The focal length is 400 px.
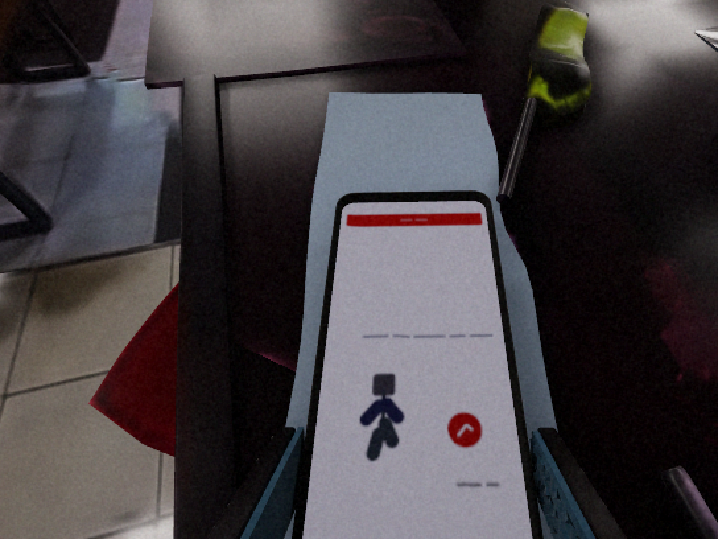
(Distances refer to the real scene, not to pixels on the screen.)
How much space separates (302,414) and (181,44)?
11.91 inches

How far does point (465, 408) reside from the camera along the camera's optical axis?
0.425 feet

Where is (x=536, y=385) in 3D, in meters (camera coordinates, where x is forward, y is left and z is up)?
(0.155, -0.075, -0.048)

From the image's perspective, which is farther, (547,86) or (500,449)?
(547,86)

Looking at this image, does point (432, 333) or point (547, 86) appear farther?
point (547, 86)

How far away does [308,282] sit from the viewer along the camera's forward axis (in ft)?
0.64

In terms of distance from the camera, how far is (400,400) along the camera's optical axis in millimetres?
135

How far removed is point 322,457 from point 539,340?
4.07 inches

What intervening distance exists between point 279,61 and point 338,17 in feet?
0.25

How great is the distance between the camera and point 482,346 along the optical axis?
0.14 metres

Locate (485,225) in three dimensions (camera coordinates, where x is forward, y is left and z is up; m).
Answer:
(0.173, -0.058, 0.020)

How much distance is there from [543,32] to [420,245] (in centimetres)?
24.6

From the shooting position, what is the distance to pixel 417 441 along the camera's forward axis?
0.13 meters

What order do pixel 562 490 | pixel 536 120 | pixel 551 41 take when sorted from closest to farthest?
pixel 562 490 → pixel 536 120 → pixel 551 41

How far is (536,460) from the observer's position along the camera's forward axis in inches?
4.70

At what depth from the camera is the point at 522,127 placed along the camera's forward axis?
235 mm

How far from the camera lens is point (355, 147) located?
25.0 centimetres

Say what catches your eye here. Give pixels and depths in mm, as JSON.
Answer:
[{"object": "smartphone", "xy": [405, 489], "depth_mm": 119}]
